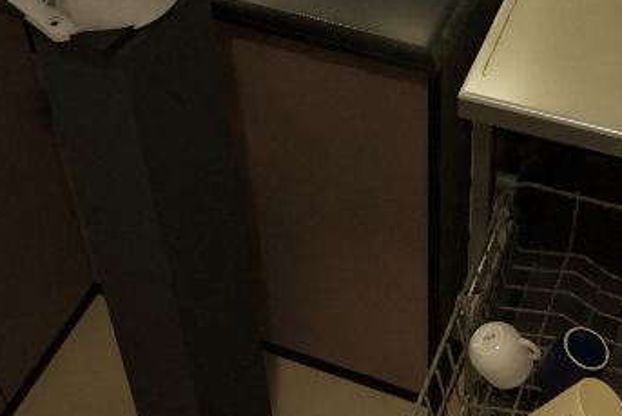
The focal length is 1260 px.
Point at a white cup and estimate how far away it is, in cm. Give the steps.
Position in the image: (497, 362)
Edge pixels: (474, 334), (528, 376)
Size in pixels = sqrt((528 - 474)^2 + (376 - 334)^2) = 68 px
Real size: about 8.1 cm
Depth = focal length * real size / size in pixels = 1260 * 8.1 / 68 = 150.1 cm
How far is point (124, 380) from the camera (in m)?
2.133
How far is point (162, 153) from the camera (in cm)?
143.0
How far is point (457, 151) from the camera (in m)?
1.712
